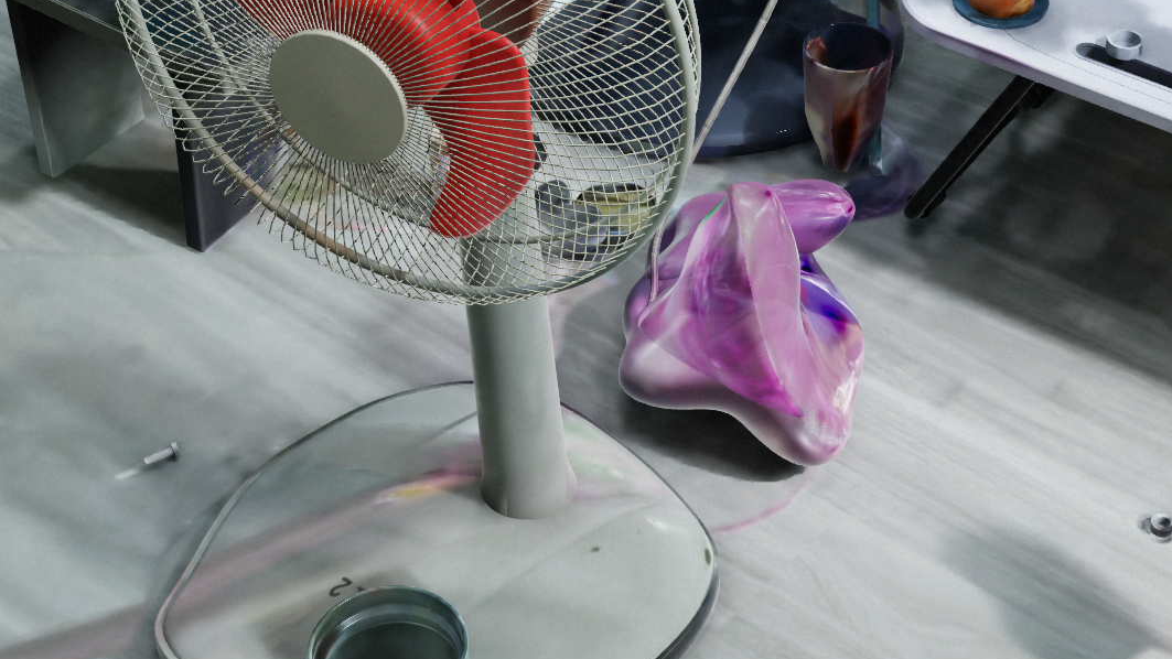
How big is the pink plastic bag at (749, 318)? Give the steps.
True size ≈ 18.1 cm
Opposite edges: (623, 310), (859, 325)
Size in the image = √((859 - 623)² + (325 - 310)²) = 236 px
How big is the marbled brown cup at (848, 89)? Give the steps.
True size ≈ 13.1 cm
Opposite edges: (848, 22), (848, 170)
Size in the image = 170 - 22 = 148 px
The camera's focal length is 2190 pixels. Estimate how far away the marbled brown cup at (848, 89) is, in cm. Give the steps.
Distance = focal length × true size / size in the image = 2190 × 13.1 / 148 = 193.8 cm
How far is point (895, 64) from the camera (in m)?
2.04
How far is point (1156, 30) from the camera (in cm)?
165.5
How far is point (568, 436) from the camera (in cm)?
159.8
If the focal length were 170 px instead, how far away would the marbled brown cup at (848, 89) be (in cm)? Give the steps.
Distance = focal length × true size / size in the image = 170 × 13.1 / 148 = 15.0 cm
